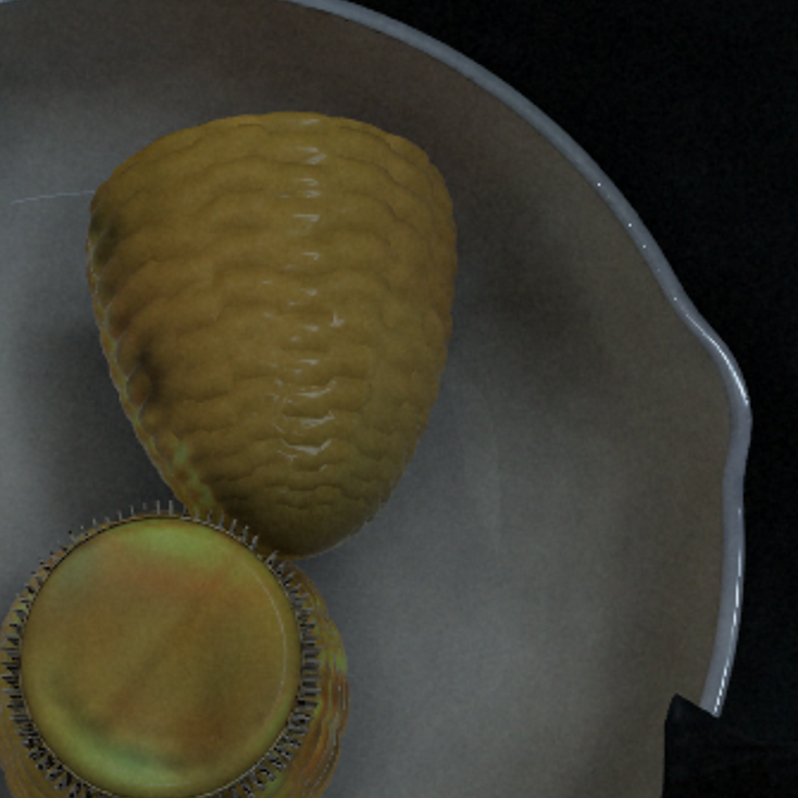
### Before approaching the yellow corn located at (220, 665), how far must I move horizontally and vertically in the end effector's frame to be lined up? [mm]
Shift 3 mm left and 10 mm down.

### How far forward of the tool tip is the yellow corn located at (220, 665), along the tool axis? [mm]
Around 39 mm forward.

